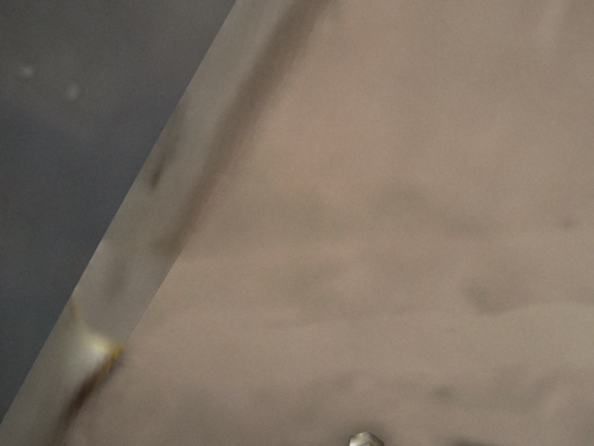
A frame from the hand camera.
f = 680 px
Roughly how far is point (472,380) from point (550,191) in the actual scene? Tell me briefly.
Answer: Going straight from point (472,380) to point (550,191) covers 3.6 cm.
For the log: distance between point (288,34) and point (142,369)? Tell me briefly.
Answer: Going straight from point (288,34) to point (142,369) covers 6.2 cm.
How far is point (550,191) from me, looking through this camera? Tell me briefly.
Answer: Measured from the camera, point (550,191) is 10.4 cm away.
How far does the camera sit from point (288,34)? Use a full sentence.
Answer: Seen from the camera, point (288,34) lies at a depth of 10.1 cm.
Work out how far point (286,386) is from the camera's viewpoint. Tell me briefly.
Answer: The scene depth at point (286,386) is 12.0 cm.
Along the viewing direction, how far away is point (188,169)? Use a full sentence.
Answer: Relative to the camera, point (188,169) sits at a depth of 11.2 cm.
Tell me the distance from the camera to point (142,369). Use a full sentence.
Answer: In this image, the depth of point (142,369) is roughly 12.0 cm.
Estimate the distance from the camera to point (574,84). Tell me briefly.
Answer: The scene depth at point (574,84) is 9.8 cm.
